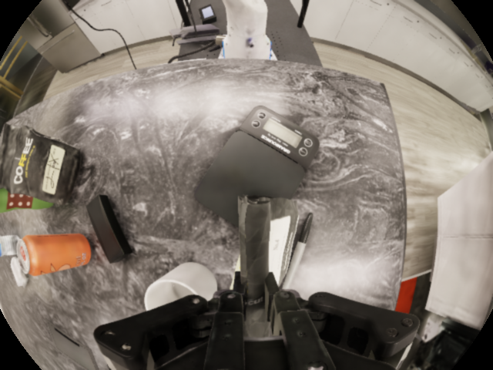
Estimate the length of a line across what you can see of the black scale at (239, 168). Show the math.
Actual span ~ 12.8 cm
Opposite edges: (223, 146), (294, 194)
Span in the image = sqrt((294 - 223)**2 + (194 - 146)**2) = 86 px
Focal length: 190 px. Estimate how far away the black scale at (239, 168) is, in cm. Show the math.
Distance = focal length * actual span / span in the image = 190 * 12.8 / 86 = 28.3 cm
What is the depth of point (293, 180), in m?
0.27
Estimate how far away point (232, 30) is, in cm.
38.7
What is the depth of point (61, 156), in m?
0.25
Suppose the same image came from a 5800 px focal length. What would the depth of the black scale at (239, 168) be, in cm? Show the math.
Distance = focal length * actual span / span in the image = 5800 * 12.8 / 86 = 863.3 cm
